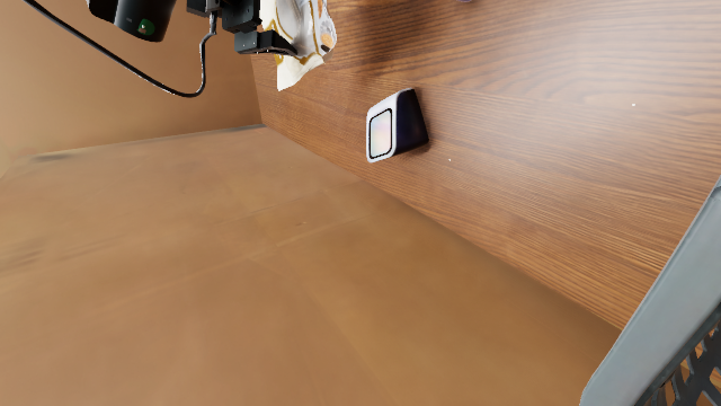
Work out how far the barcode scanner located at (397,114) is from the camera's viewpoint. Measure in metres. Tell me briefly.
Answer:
0.473 m.
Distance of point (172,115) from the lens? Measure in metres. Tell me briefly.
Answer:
About 1.018 m from the camera.
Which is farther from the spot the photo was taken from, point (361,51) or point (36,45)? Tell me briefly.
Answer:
I think point (36,45).
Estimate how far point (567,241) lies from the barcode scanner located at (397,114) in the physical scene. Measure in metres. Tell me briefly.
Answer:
Close to 0.312 m.
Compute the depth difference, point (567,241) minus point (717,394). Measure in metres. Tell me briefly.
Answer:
The gap is 0.223 m.
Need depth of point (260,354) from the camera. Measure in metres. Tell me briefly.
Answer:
Close to 0.310 m.
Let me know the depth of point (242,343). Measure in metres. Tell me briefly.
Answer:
Point (242,343) sits about 0.321 m away.
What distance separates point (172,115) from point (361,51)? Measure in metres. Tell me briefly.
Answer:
Looks like 0.809 m.
